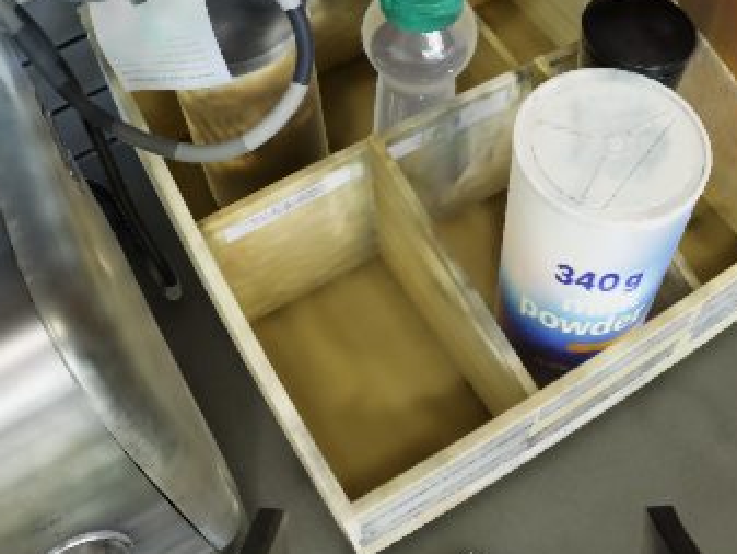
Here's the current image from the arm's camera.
**Question:** The clear bottle located at (412, 3) is how far from the camera? Give it in millimeters.
**Answer:** 358

**Question:** Quick one: depth of the spot at (672, 344)? Give it in millimeters.
**Answer:** 414

**Question:** What distance is the spot at (342, 12) from the camera at? Give it in millimeters.
**Answer:** 541

**Question:** Relative to the spot at (617, 379), how far back does the spot at (162, 97) sit? Give it in millimeters.
**Answer:** 113

**Question:** Work out whether the spot at (3, 86) or the spot at (455, 535) is the more distant one.
**Answer:** spot at (455, 535)

**Question:** What's the z-distance of the spot at (51, 3) from the camera? Give it in millimeters.
**Answer:** 458

**Question:** What is the distance between the spot at (51, 3) and the clear bottle located at (412, 3), measured point to point? Give it in millimeters.
**Answer:** 233

